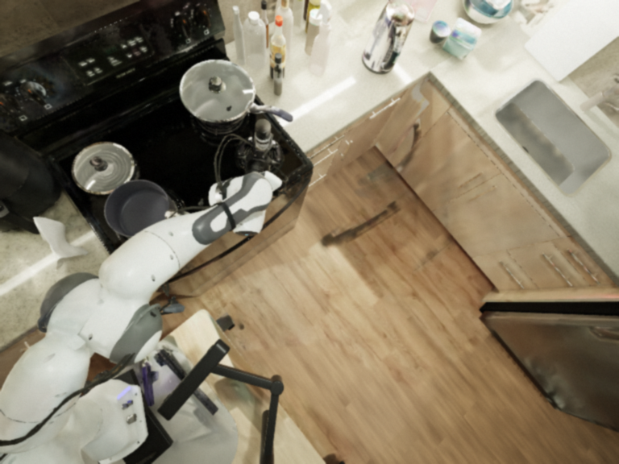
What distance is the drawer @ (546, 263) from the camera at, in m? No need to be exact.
Around 1.5 metres
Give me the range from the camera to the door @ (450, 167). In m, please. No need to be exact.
Around 1.7 metres
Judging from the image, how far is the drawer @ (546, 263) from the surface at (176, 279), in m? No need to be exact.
Around 1.8 metres
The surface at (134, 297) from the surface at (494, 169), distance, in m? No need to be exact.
Around 1.6 metres
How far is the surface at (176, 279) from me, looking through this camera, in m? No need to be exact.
Around 1.0 metres
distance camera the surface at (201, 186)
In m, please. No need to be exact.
Around 1.0 metres
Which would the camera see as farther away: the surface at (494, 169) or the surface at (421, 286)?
The surface at (421, 286)
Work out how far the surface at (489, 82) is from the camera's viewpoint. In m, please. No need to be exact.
Around 1.4 metres
